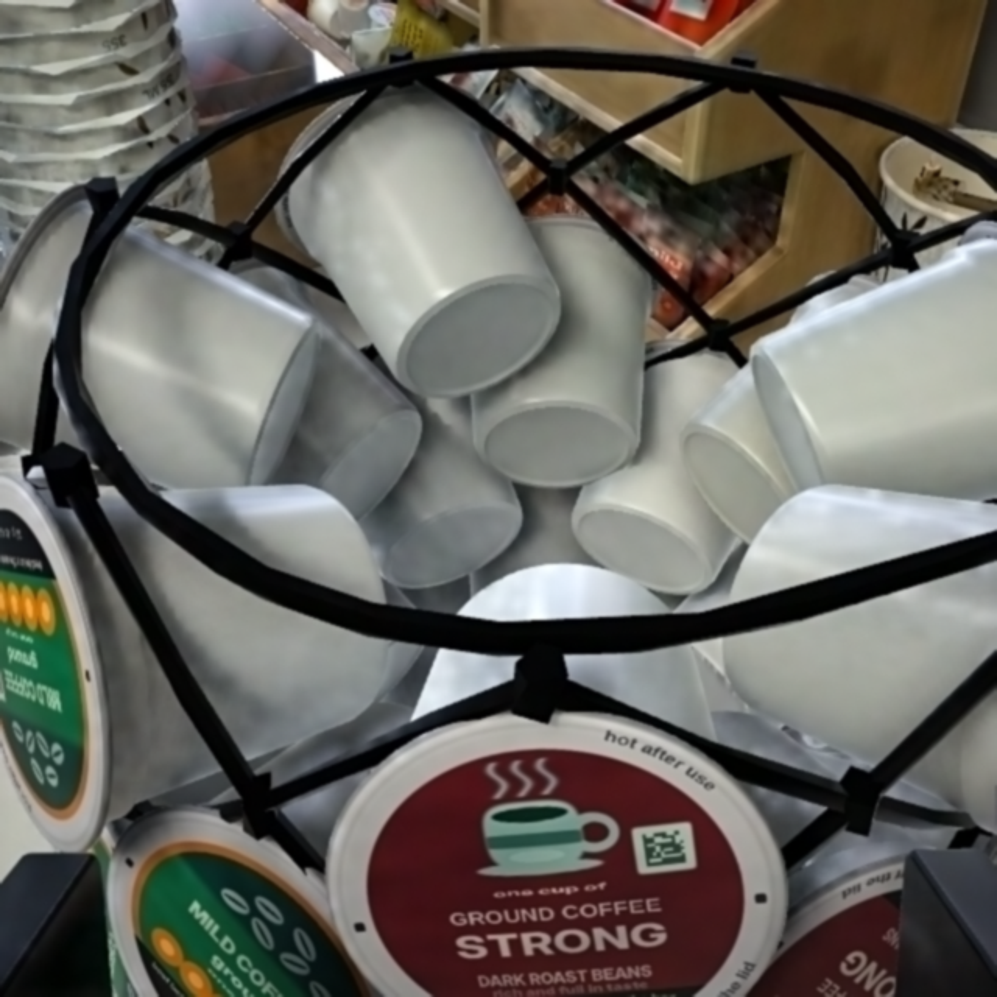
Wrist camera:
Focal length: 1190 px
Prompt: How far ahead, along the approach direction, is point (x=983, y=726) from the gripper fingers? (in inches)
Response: 0.5in

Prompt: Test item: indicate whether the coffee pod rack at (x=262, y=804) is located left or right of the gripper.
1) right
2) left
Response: 2

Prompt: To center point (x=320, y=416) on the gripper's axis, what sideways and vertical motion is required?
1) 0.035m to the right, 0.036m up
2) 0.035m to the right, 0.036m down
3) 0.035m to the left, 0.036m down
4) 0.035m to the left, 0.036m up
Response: 4

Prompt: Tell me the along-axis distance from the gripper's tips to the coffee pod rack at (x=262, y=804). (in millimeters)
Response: 9mm

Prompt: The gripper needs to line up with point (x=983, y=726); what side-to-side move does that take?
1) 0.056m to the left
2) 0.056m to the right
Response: 2

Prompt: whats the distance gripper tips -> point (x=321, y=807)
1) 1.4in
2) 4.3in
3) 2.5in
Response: 1

